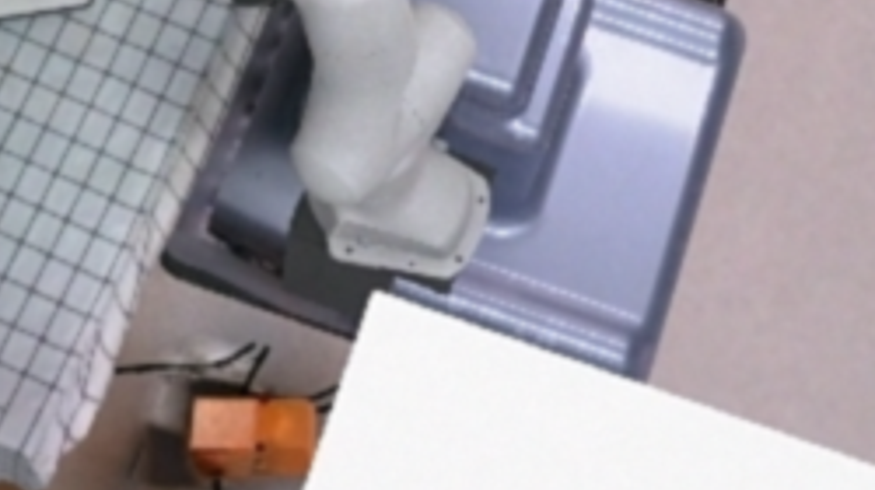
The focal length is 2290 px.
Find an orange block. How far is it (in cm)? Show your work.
Location: (236, 432)
Edge pixels: (189, 435), (314, 435)
Apparent size = 314 - 189 = 125 px
True size ~ 18.1 cm
Distance = focal length * true size / apparent size = 2290 * 18.1 / 125 = 331.6 cm
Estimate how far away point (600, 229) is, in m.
3.19
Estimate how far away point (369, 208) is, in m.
2.67
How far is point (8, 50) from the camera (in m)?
2.84
